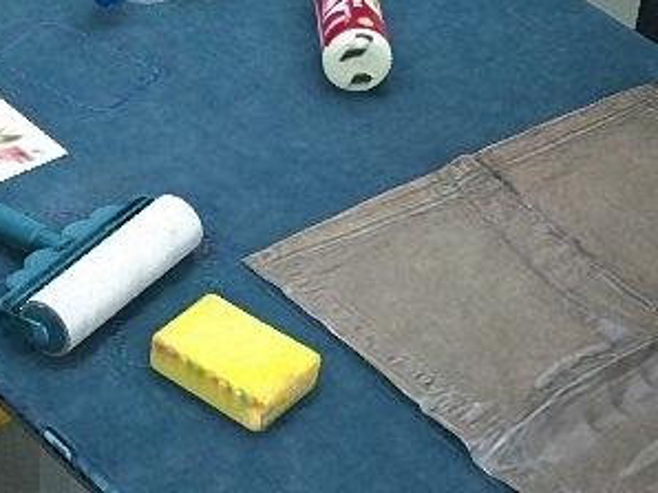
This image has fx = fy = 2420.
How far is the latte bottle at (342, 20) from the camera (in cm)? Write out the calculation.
Physical size ~ 5.2 cm
Edges: (318, 24), (381, 14)
Size in pixels = sqrt((381 - 318)**2 + (24 - 14)**2) = 64 px
Distance = focal length * physical size / size in pixels = 2420 * 5.2 / 64 = 196.6 cm
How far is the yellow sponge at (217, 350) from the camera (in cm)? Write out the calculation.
Physical size ~ 10.3 cm
Edges: (172, 321), (297, 400)
Size in pixels = sqrt((297 - 172)**2 + (400 - 321)**2) = 148 px
Distance = focal length * physical size / size in pixels = 2420 * 10.3 / 148 = 168.4 cm
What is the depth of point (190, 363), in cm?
165.7
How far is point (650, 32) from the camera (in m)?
2.257
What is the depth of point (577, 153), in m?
1.914
